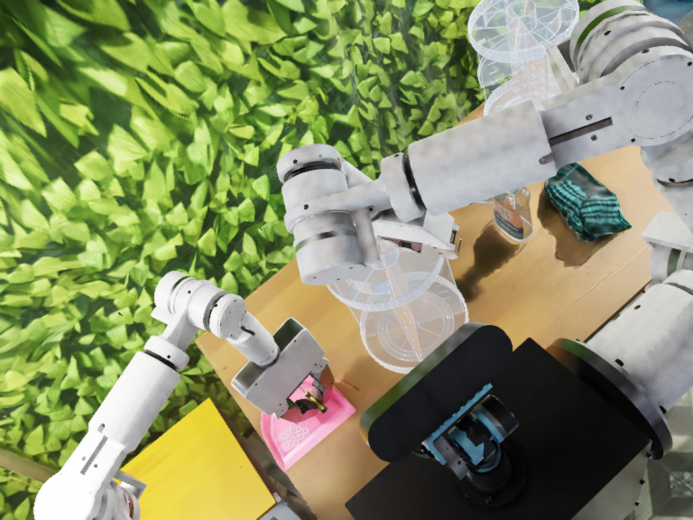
1. Need depth of the spot at pixel (x=325, y=307) from the camera. Give it in metres. Number only.
1.50
2. The green plaid cloth @ (x=581, y=208) is less than 3 m from camera, true? True or false?
true
3. Tell me which of the spot at pixel (x=515, y=322) and the spot at pixel (x=441, y=134) is more distant from the lens.
spot at pixel (x=515, y=322)
4. Looking at this photo, what's the depth of the spot at pixel (x=509, y=310) (metres)? Number only.
1.35
5. I'd like to know how much farther the spot at pixel (x=628, y=174) is than the spot at pixel (x=599, y=139) from where the camera is. Give it in metres. Number only.
0.87
6. From where this photo was taken, how far away is the spot at pixel (x=637, y=239) (metres)? Number only.
1.35
